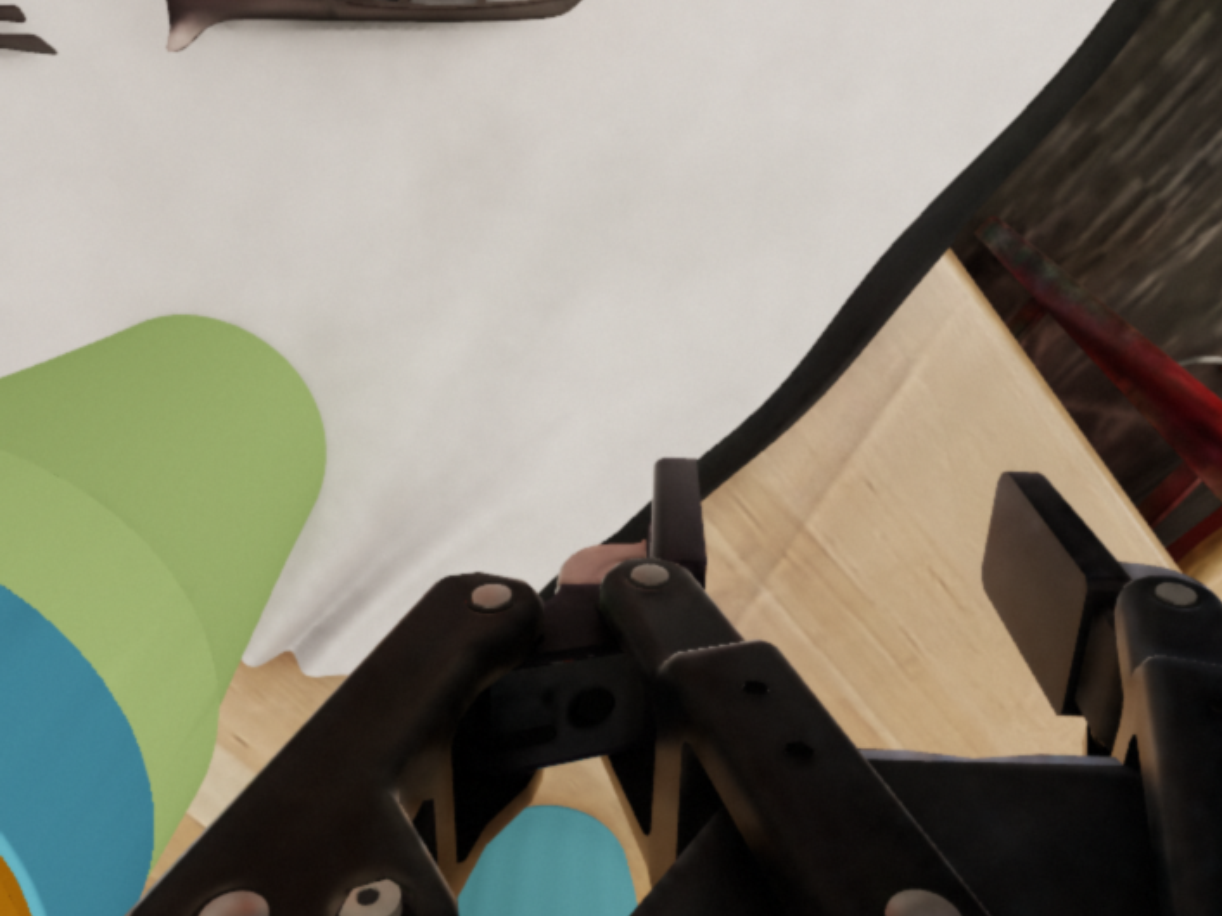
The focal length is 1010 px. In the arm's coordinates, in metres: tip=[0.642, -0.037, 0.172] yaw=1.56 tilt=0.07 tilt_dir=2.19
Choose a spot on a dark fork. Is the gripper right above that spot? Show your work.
Dark fork: at (196, 4)
Going straight down, the gripper lands at: (748, 340)
Offset right in the image: about -0.137 m
Offset up in the image: about 0.079 m
Image right, in the arm's axes = (cos(yaw), sin(yaw)) = (cos(1.56), sin(1.56)) = (0.011, 1.000)
Image up, in the arm's axes = (-sin(yaw), cos(yaw)) = (-1.000, 0.011)
Move = offset right * image right + offset up * image up = -0.137 * (0.011, 1.000) + 0.079 * (-1.000, 0.011) = (-0.081, -0.136) m
Goal = tip + move = (0.642, -0.037) + (-0.081, -0.136) = (0.561, -0.173) m
Distance to move = sqrt((-0.081)^2 + (-0.136)^2) = 0.158 m
Lined up (within 0.02 m)? 0.158 >= 0.02, so no
